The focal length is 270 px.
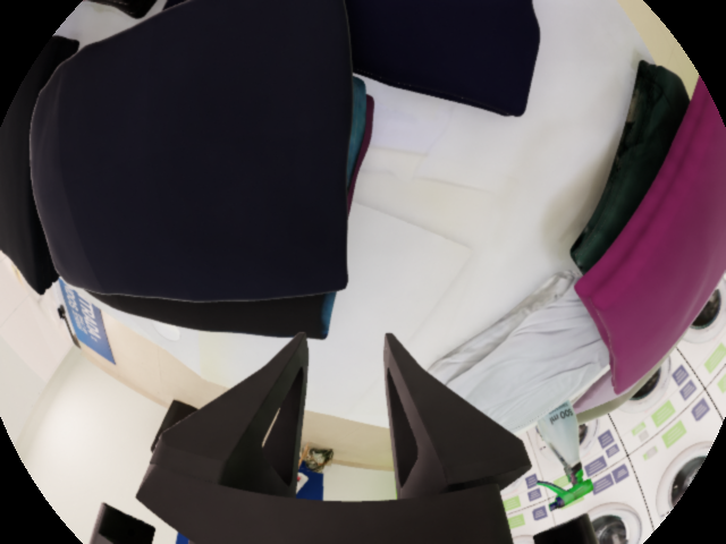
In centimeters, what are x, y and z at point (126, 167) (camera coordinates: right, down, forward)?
(-13.5, -6.0, 10.3)

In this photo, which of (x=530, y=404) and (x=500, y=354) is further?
(x=530, y=404)

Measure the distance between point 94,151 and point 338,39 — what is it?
6.23 inches

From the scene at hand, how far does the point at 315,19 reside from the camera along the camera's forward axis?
84 mm

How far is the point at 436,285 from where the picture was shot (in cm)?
22.4

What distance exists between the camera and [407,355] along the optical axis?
8.8 centimetres

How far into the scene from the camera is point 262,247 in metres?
0.14

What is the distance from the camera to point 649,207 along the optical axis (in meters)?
0.12

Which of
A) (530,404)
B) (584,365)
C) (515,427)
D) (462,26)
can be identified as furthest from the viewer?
(515,427)

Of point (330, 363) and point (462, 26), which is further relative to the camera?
point (330, 363)

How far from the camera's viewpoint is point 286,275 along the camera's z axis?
0.15 metres

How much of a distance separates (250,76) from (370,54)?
0.07 m

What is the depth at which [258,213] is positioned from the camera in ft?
0.42

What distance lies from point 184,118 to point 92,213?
10.5 cm

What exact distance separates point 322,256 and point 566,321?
0.24 m

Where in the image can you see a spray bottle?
[555, 427]

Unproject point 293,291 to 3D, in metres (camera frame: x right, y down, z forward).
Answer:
(-0.042, 0.012, 0.158)

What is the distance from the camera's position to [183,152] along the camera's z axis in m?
0.10
